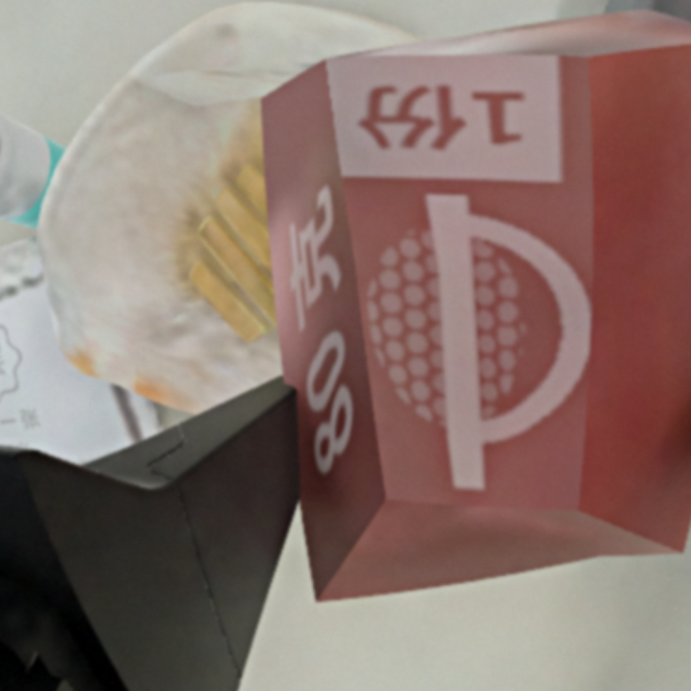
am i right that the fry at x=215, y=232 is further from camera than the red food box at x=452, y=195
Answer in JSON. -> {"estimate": true}
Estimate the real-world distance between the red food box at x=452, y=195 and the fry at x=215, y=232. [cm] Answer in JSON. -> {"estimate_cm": 12.4}
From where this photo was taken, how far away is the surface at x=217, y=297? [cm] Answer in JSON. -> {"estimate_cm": 18.9}
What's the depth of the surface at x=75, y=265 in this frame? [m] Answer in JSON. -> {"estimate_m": 0.175}
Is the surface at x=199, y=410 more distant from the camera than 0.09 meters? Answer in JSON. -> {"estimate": true}
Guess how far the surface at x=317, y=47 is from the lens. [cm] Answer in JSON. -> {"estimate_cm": 19.8}
